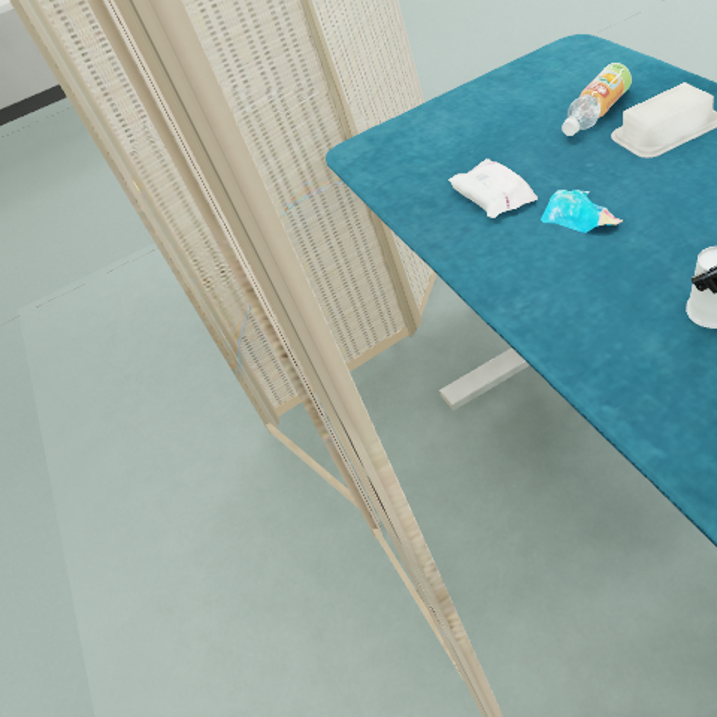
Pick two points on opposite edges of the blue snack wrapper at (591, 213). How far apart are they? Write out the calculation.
True size ≈ 12.9 cm
Opposite edges: (549, 202), (621, 221)
Size in the image = sqrt((621 - 549)^2 + (221 - 202)^2) = 74 px
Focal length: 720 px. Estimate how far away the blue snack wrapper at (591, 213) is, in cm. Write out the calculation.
Distance from the camera = focal length * true size / size in the image = 720 * 12.9 / 74 = 125.5 cm
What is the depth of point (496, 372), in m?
1.992
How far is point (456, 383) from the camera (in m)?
1.998
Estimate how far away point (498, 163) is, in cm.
135.3
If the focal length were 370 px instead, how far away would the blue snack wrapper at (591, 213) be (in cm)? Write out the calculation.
Distance from the camera = focal length * true size / size in the image = 370 * 12.9 / 74 = 64.5 cm
